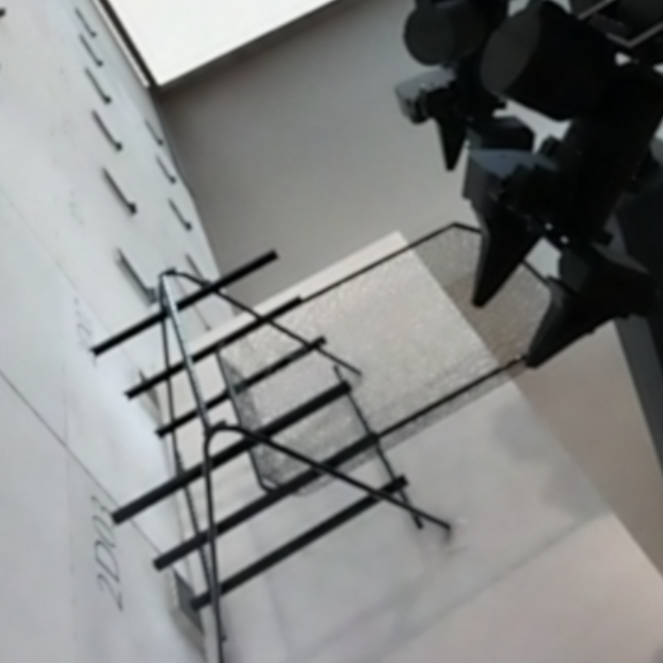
pixel (x=560, y=213) depth (from camera):
0.59 m
pixel (x=445, y=182) z-depth:
2.94 m
pixel (x=65, y=55) z-depth:
2.33 m
Euclidean pixel (x=487, y=633)–pixel (x=641, y=395):
0.84 m
distance camera to pixel (x=439, y=430):
1.01 m
